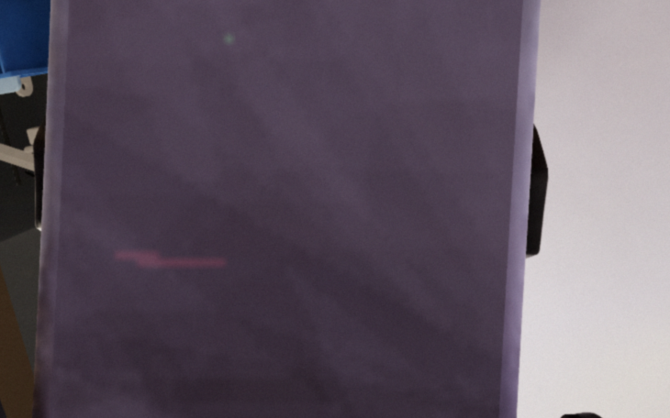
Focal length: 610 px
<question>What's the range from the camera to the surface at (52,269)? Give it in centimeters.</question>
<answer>9.0</answer>
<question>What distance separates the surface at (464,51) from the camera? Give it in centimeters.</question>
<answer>9.4</answer>
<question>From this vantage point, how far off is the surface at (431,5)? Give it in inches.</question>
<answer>3.7</answer>
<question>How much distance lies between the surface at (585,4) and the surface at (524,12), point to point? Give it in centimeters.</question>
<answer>64.1</answer>
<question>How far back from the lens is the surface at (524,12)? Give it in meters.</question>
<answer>0.094</answer>
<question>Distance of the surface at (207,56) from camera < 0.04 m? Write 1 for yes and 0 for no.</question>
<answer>0</answer>
